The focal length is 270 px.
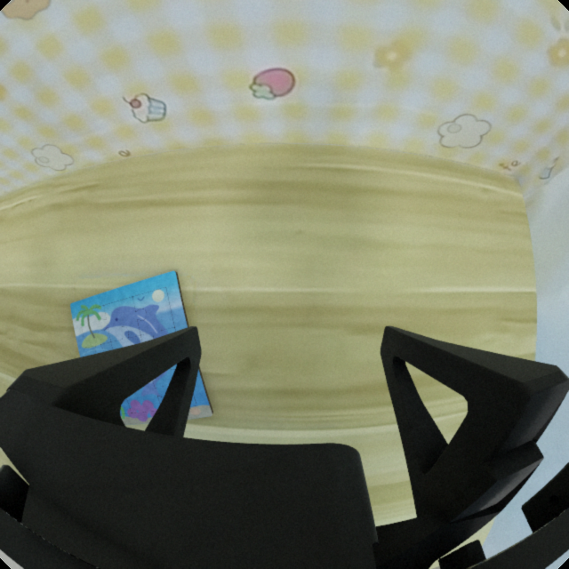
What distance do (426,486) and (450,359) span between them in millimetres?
45

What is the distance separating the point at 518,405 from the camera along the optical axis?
3.6 centimetres

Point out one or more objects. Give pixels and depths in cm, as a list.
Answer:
- blue dolphin puzzle board (178, 308): 24.5 cm

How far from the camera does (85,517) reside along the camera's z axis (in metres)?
0.02

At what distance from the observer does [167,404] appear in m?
0.09

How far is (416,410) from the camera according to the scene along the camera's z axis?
8.5cm

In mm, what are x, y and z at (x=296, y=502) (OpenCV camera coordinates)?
(1, 25, 24)

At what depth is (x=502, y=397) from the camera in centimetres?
4.1

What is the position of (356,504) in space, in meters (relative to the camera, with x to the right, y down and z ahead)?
(0.008, 0.025, 0.023)

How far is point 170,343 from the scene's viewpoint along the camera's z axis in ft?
0.27

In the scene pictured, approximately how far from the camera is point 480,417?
0.05 m

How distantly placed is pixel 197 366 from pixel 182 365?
0.01 metres

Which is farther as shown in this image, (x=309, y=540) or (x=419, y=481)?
(x=419, y=481)

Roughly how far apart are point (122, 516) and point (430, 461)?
92 mm

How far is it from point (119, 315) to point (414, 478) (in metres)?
0.28

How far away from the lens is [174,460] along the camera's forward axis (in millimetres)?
29

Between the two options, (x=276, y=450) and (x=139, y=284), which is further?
(x=139, y=284)

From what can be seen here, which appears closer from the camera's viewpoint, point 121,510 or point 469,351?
point 121,510
